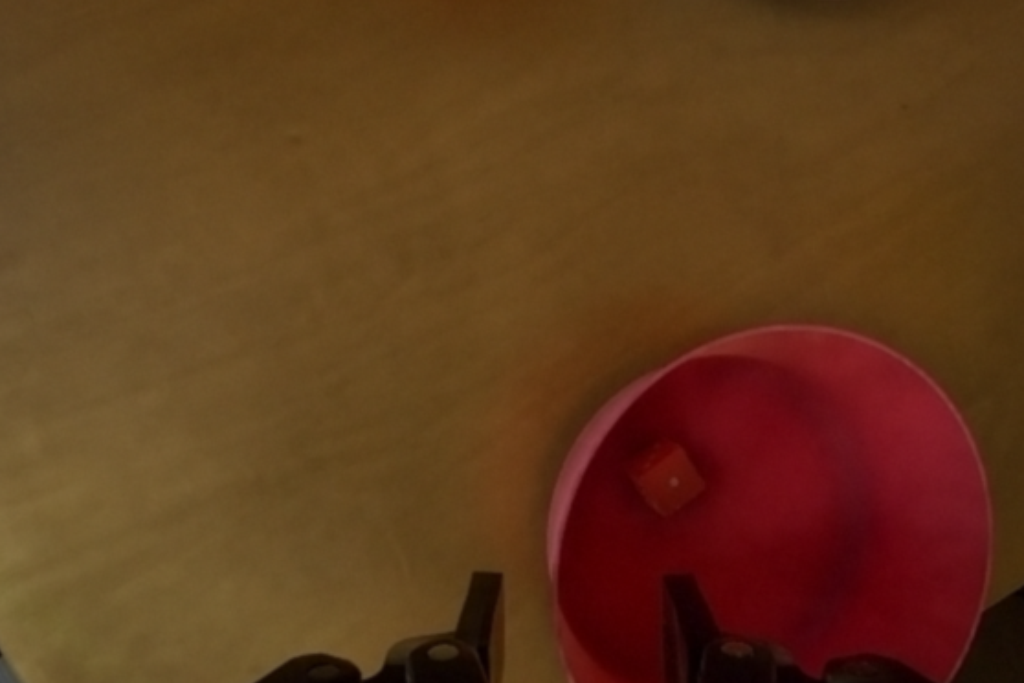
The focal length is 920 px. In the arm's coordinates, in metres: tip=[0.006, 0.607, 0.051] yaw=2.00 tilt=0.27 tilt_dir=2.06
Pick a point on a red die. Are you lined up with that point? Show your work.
Red die: pixel (665, 487)
Where the gripper would land: (554, 578)
Gap right in the image ≈ 0.035 m
Gap up in the image ≈ 0.016 m
Image right, in the arm's axes = (cos(yaw), sin(yaw)) = (cos(2.00), sin(2.00)) = (-0.416, 0.909)
Image up, in the arm's axes = (-sin(yaw), cos(yaw)) = (-0.909, -0.416)
Move = gap right × image right + gap up × image up = 0.035 × (-0.416, 0.909) + 0.016 × (-0.909, -0.416) = (-0.029, 0.025) m
Goal = tip + move = (0.006, 0.607) + (-0.029, 0.025) = (-0.023, 0.632) m
Distance to move = √((-0.029)² + 0.025²) = 0.038 m
Lined up (within 0.02 m)? 0.038 ≥ 0.02, so no
